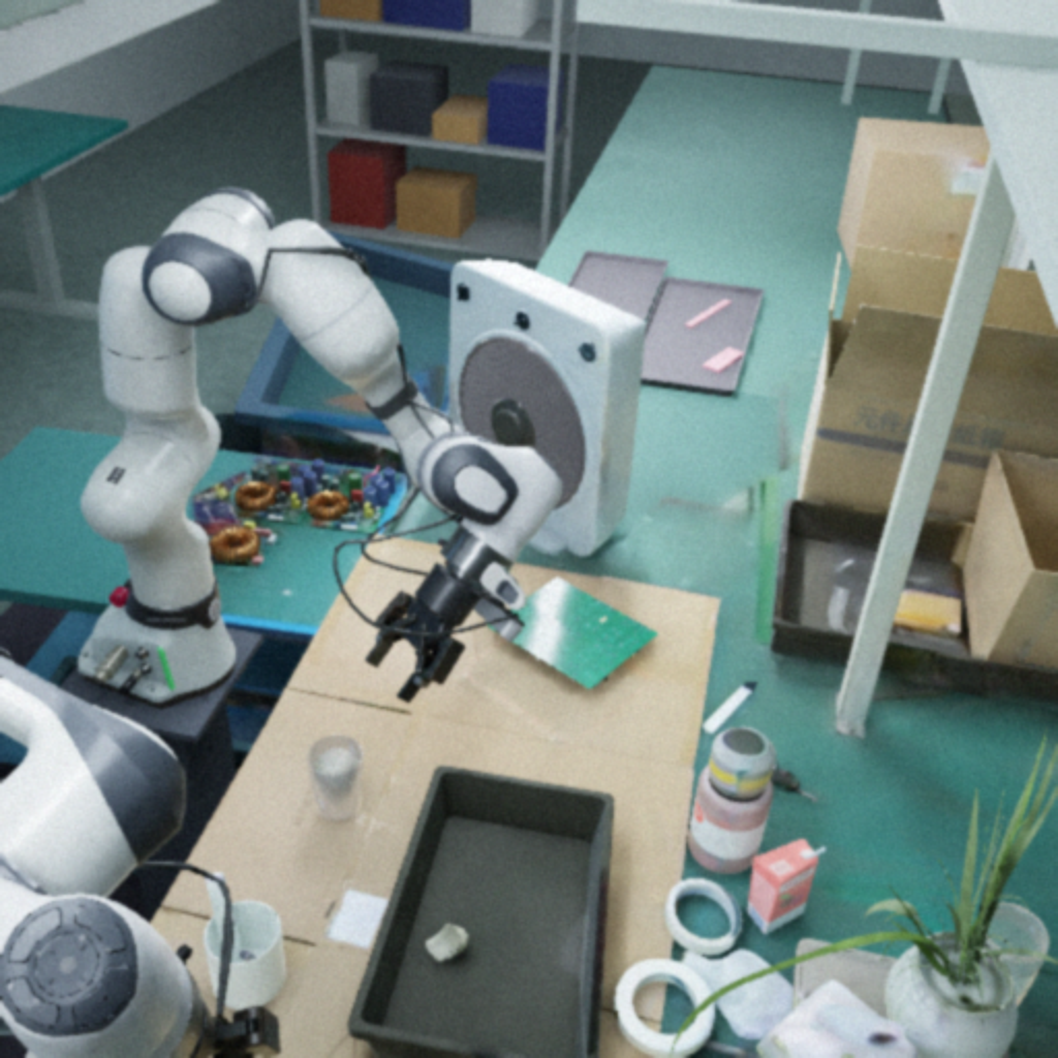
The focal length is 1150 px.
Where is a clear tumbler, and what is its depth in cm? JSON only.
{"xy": [348, 796], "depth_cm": 148.2}
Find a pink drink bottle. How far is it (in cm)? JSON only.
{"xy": [732, 844], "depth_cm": 143.3}
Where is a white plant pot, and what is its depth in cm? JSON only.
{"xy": [945, 982], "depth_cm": 116.2}
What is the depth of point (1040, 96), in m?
1.084
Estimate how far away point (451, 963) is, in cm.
133.8
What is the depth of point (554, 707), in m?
1.699
